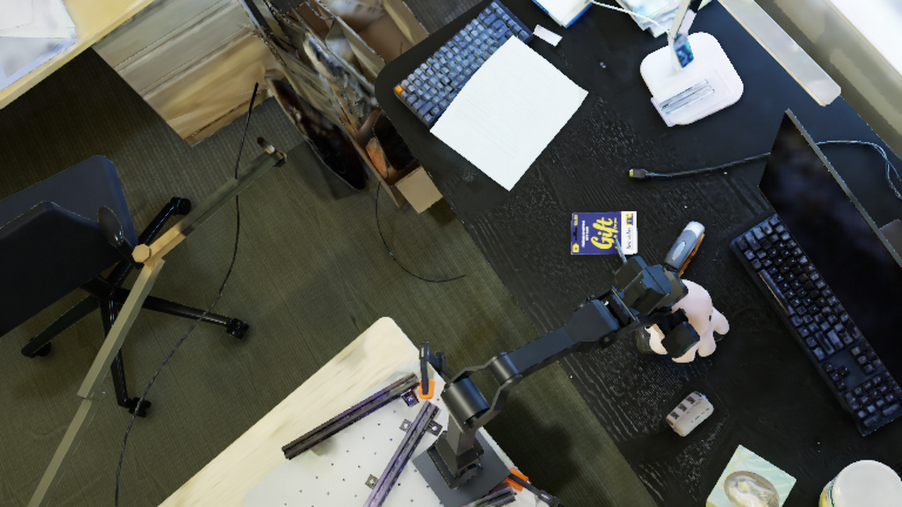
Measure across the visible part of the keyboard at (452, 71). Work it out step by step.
True size ≈ 31.9 cm
Endpoints: (410, 110), (515, 16)
Apparent size = √((515 − 410)² + (110 − 16)²) = 141 px
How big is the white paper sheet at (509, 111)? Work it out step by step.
True size ≈ 28.3 cm
Endpoints: (471, 162), (547, 62)
Apparent size = √((547 − 471)² + (162 − 62)²) = 126 px
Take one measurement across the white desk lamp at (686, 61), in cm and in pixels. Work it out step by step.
True size ≈ 17.8 cm
Endpoints: (644, 82), (720, 45)
Apparent size = √((720 − 644)² + (82 − 45)²) = 85 px
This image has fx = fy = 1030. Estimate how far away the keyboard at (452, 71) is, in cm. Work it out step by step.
Depth = focal length × true size ÷ apparent size = 1030 × 31.9 ÷ 141 = 233.0 cm
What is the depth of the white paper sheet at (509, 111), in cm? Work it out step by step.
Depth = focal length × true size ÷ apparent size = 1030 × 28.3 ÷ 126 = 231.3 cm
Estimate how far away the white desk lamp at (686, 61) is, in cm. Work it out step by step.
Depth = focal length × true size ÷ apparent size = 1030 × 17.8 ÷ 85 = 215.7 cm
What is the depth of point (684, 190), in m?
2.115
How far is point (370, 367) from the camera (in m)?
2.100
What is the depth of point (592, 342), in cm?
163.8
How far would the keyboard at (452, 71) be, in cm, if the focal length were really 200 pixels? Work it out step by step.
Depth = focal length × true size ÷ apparent size = 200 × 31.9 ÷ 141 = 45.2 cm
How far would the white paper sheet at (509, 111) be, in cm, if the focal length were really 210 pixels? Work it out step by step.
Depth = focal length × true size ÷ apparent size = 210 × 28.3 ÷ 126 = 47.2 cm
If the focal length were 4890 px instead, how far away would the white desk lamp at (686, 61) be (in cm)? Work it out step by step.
Depth = focal length × true size ÷ apparent size = 4890 × 17.8 ÷ 85 = 1024.0 cm
